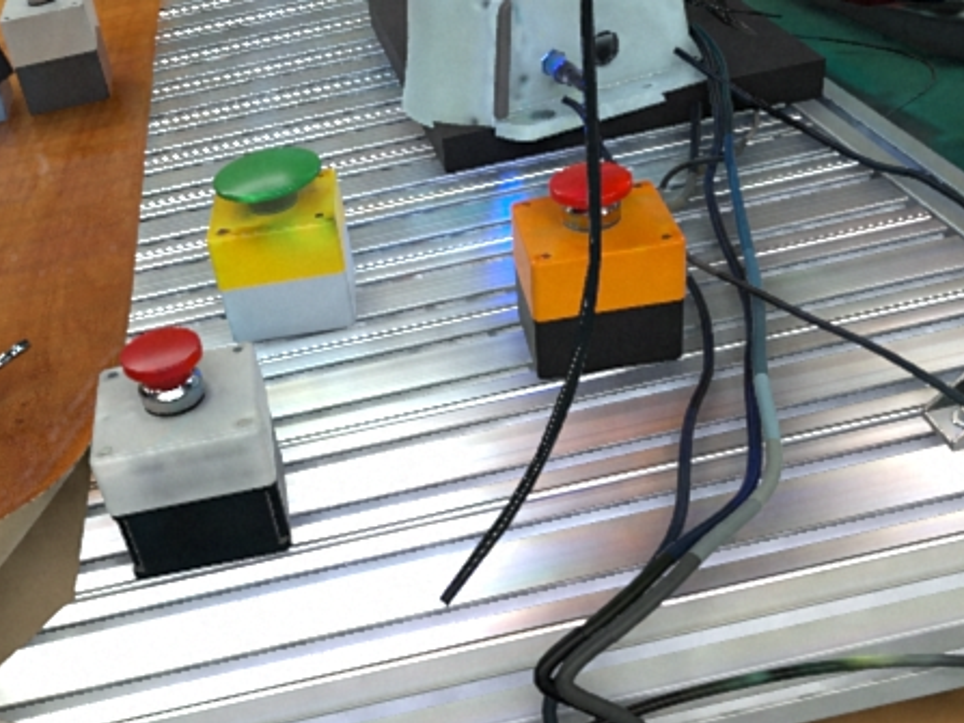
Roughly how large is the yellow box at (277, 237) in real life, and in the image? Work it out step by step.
True span ≈ 10.2 cm
Edges: (261, 151), (295, 334)
Span in the image = √((295 - 261)² + (334 - 151)²) = 186 px
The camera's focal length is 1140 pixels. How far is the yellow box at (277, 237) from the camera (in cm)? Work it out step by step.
Depth = focal length · true span / span in the image = 1140 · 10.2 / 186 = 62.5 cm
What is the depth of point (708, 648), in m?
0.423
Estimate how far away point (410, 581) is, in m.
0.477
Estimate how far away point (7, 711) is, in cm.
46.4
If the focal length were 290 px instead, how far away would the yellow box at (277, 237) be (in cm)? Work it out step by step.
Depth = focal length · true span / span in the image = 290 · 10.2 / 186 = 15.9 cm
